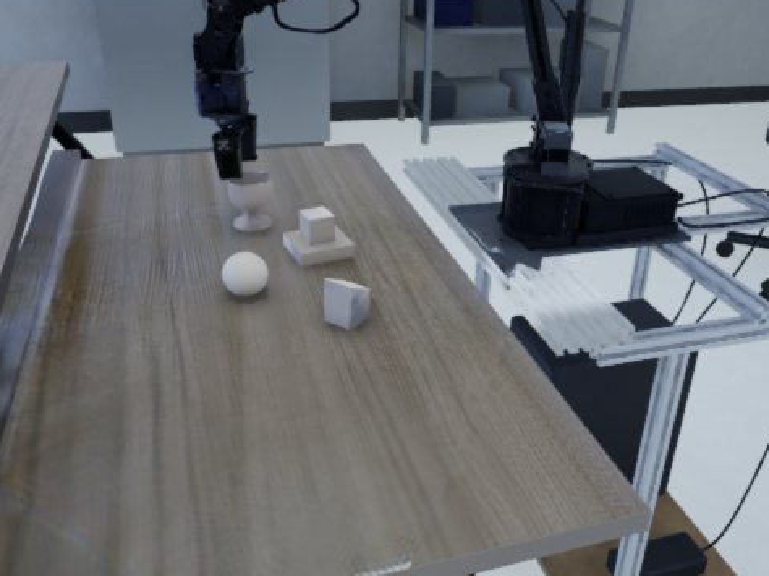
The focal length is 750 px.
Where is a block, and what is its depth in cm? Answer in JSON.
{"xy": [339, 300], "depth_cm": 66.2}
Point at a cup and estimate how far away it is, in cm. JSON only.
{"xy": [253, 191], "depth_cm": 82.8}
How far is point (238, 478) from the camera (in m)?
0.500
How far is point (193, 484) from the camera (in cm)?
49.2
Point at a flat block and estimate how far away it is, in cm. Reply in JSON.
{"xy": [301, 254], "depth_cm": 77.2}
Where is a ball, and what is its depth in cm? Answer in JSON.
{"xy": [242, 274], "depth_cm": 69.5}
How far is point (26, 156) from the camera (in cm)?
65.3
